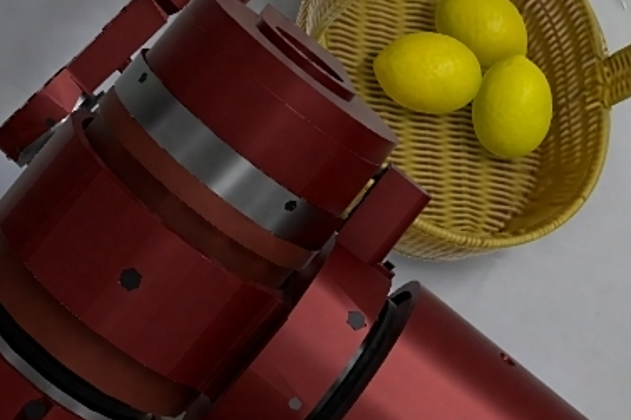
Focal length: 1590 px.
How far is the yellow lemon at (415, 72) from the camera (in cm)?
115.9
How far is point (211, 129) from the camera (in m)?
0.488
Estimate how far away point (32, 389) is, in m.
0.489
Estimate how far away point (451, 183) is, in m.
1.163
